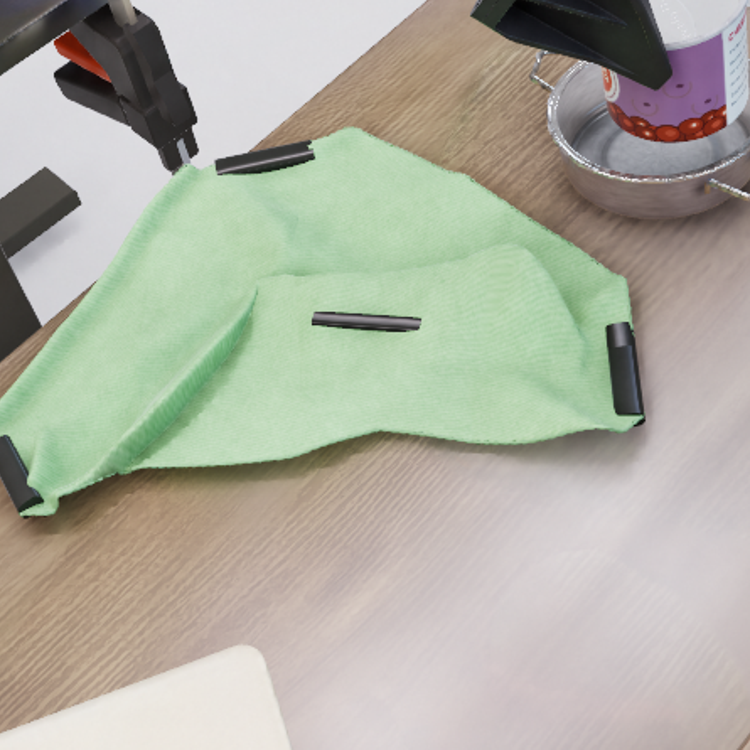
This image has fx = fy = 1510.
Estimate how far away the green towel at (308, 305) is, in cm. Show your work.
Real size ≈ 25.3 cm
Edge pixels: (45, 344), (601, 263)
Size in the image = sqrt((601 - 45)^2 + (344 - 263)^2) = 562 px
Distance from the camera = focal length * real size / size in the image = 1510 * 25.3 / 562 = 68.0 cm
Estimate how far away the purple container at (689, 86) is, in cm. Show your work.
Real size ≈ 6.1 cm
Edge pixels: (613, 119), (748, 62)
Size in the image = sqrt((748 - 613)^2 + (119 - 62)^2) = 147 px
Distance from the camera = focal length * real size / size in the image = 1510 * 6.1 / 147 = 62.7 cm
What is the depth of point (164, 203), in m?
0.74
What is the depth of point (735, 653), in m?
0.53
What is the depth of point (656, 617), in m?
0.55
